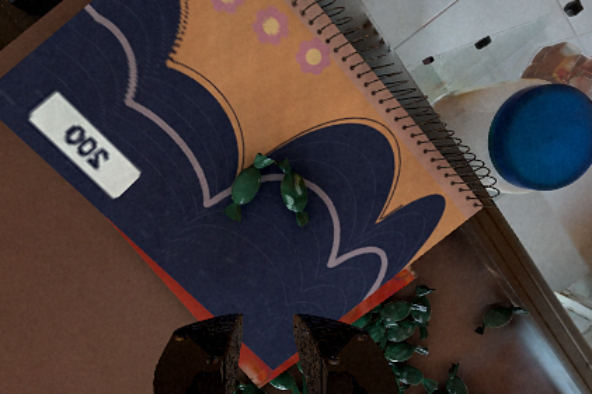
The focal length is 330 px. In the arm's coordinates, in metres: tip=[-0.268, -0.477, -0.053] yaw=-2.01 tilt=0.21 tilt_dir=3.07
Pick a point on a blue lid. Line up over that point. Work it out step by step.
Blue lid: at (545, 143)
Where the gripper would land: (261, 284)
Error right in the image ≈ 0.321 m
Error up in the image ≈ 0.097 m
Image right, in the arm's axes = (cos(yaw), sin(yaw)) = (cos(-2.01), sin(-2.01)) = (-0.425, -0.905)
Image up, in the arm's axes = (-sin(yaw), cos(yaw)) = (0.905, -0.425)
Move = error right · image right + error up · image up = 0.321 · (-0.425, -0.905) + 0.097 · (0.905, -0.425) = (-0.049, -0.332) m
Target = tip + move = (-0.268, -0.477) + (-0.049, -0.332) = (-0.317, -0.809) m
Length of the move = √((-0.049)² + (-0.332)²) = 0.336 m
Lined up to begin with (within 0.02 m)? 0.336 ≥ 0.02, so no
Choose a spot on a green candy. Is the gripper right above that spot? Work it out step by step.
Green candy: at (240, 191)
Where the gripper would land: (261, 284)
Error right in the image ≈ -0.015 m
Error up in the image ≈ 0.071 m
Image right, in the arm's axes = (cos(yaw), sin(yaw)) = (cos(-2.01), sin(-2.01)) = (-0.425, -0.905)
Image up, in the arm's axes = (-sin(yaw), cos(yaw)) = (0.905, -0.425)
Move = error right · image right + error up · image up = -0.015 · (-0.425, -0.905) + 0.071 · (0.905, -0.425) = (0.071, -0.017) m
Target = tip + move = (-0.268, -0.477) + (0.071, -0.017) = (-0.197, -0.494) m
Length of the move = √(0.071² + (-0.017)²) = 0.073 m
Lined up (within 0.02 m)? 0.073 ≥ 0.02, so no
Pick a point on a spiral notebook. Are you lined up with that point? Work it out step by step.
Spiral notebook: at (171, 125)
Where the gripper would land: (261, 284)
Error right in the image ≈ -0.060 m
Error up in the image ≈ 0.113 m
Image right, in the arm's axes = (cos(yaw), sin(yaw)) = (cos(-2.01), sin(-2.01)) = (-0.425, -0.905)
Image up, in the arm's axes = (-sin(yaw), cos(yaw)) = (0.905, -0.425)
Move = error right · image right + error up · image up = -0.060 · (-0.425, -0.905) + 0.113 · (0.905, -0.425) = (0.128, 0.006) m
Target = tip + move = (-0.268, -0.477) + (0.128, 0.006) = (-0.140, -0.471) m
Length of the move = √(0.128² + 0.006²) = 0.128 m
Lined up (within 0.02 m)? 0.128 ≥ 0.02, so no
